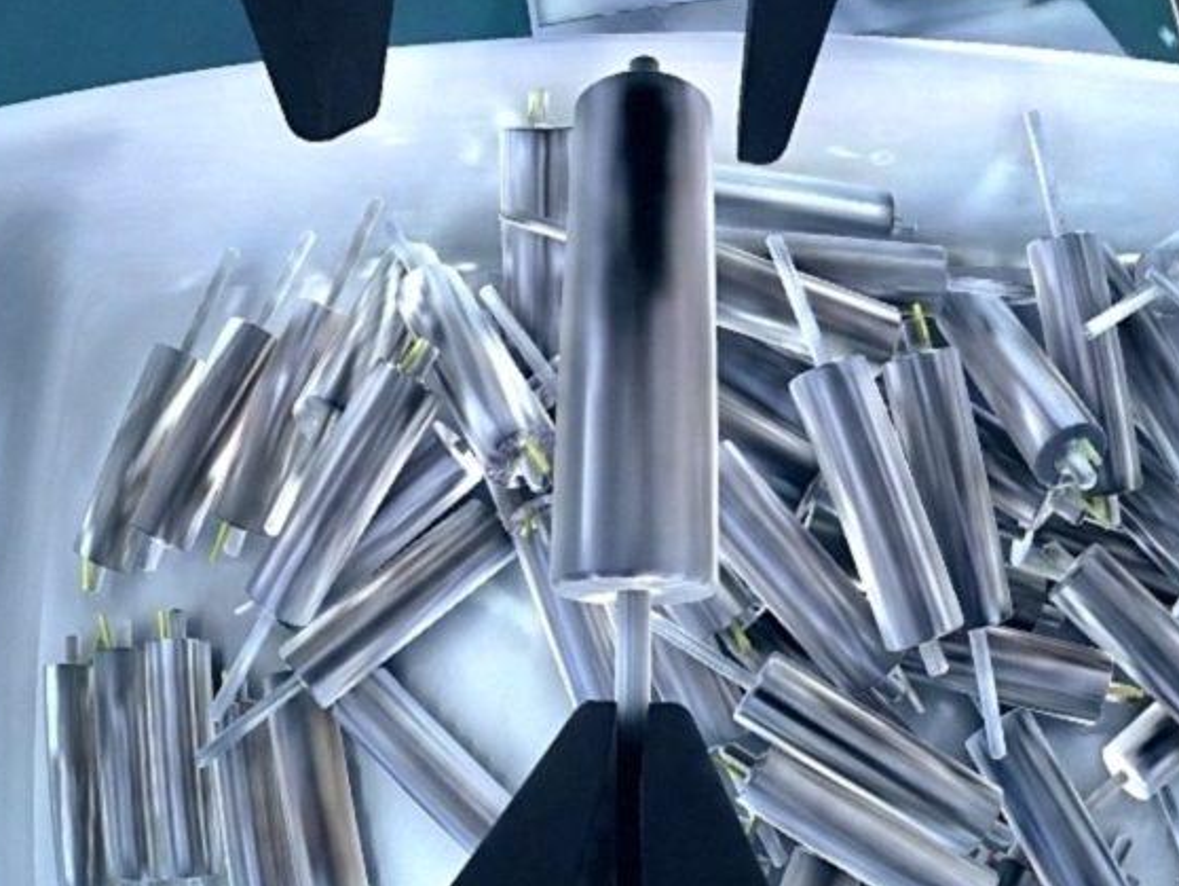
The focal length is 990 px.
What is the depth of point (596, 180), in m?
0.090
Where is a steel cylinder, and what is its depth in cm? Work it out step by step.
Position in the image: (605, 500)
Opposite edges: (554, 480), (718, 480)
Size in the image = 718 - 554 = 164 px
Real size ~ 1.4 cm
Distance from the camera = focal length * real size / size in the image = 990 * 1.4 / 164 = 8.5 cm
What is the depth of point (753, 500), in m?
0.170
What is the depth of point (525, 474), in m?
0.165
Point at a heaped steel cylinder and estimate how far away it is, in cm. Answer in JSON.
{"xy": [939, 884], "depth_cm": 16.2}
